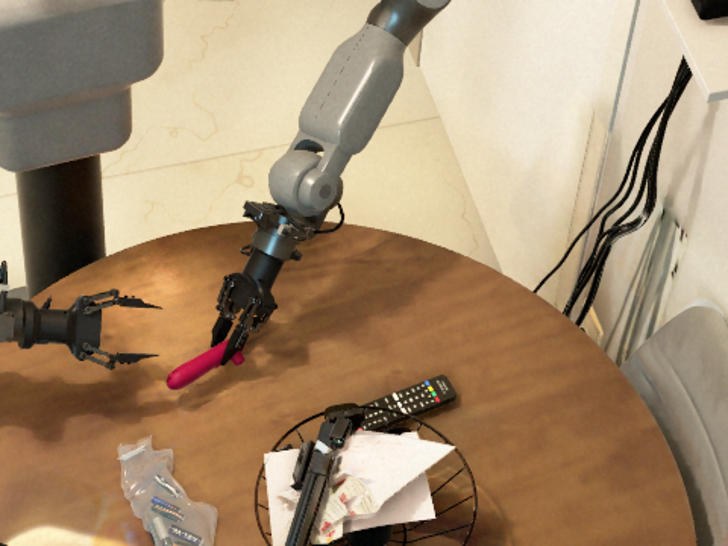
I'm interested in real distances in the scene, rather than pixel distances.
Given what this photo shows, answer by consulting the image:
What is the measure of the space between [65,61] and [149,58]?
12.3 cm

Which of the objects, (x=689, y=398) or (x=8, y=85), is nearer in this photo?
(x=8, y=85)

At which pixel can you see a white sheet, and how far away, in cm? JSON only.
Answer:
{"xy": [404, 463], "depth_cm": 322.8}

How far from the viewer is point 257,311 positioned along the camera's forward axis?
133.93 inches

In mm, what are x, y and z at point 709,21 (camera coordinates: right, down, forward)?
(428, -311, 2899)

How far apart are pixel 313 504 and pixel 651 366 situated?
0.654 meters

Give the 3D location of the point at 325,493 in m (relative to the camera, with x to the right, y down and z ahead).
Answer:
(-0.054, 0.305, 3.246)

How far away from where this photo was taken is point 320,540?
10.477ft

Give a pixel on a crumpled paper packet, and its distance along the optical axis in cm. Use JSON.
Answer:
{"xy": [332, 499], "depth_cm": 322.9}

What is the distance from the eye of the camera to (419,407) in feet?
11.299

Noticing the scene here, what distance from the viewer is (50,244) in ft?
11.840

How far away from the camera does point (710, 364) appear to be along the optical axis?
345.2 centimetres

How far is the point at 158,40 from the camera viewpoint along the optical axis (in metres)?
3.280

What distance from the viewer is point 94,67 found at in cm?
326.3

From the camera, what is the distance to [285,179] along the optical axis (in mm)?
3345

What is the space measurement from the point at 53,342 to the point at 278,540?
431 mm

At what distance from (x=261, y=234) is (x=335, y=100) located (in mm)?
220

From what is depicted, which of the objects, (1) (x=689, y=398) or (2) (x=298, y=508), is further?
(1) (x=689, y=398)
